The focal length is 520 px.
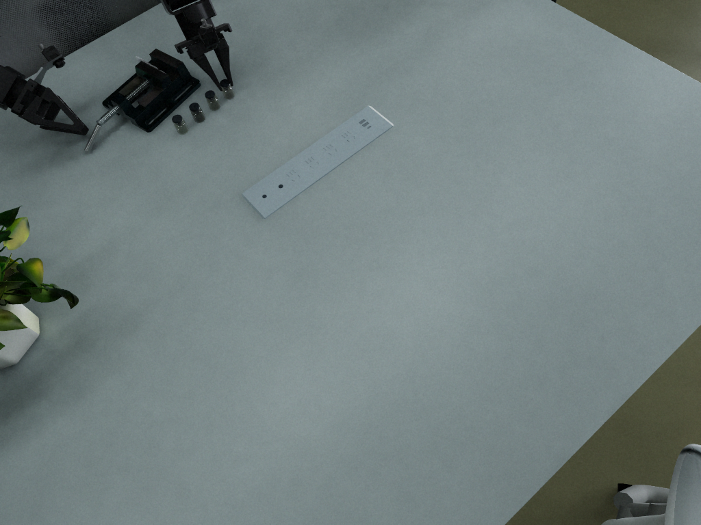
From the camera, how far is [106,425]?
0.73 meters

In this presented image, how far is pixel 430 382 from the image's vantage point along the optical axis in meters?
0.72

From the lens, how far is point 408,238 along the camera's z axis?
0.83m

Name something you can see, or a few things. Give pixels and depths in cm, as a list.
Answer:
- light grey flat strip [320,158]: 91.8 cm
- black bench vise [141,83]: 99.1 cm

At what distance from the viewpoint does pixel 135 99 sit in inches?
40.23

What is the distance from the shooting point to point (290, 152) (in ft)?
3.06

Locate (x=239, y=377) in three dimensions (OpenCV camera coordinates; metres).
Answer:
(-0.160, 0.167, 0.747)

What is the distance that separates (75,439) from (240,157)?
0.52 m

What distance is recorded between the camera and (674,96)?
3.033 ft

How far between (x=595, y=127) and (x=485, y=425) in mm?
564

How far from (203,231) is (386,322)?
1.142ft

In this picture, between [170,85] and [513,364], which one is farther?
[170,85]

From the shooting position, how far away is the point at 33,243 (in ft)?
2.90

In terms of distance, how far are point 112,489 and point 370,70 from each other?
83.5 cm

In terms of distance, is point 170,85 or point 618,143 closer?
point 618,143

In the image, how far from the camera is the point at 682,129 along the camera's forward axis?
89.0cm

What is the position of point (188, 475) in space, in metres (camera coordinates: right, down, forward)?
(-0.217, 0.286, 0.690)

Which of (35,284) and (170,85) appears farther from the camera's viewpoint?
(170,85)
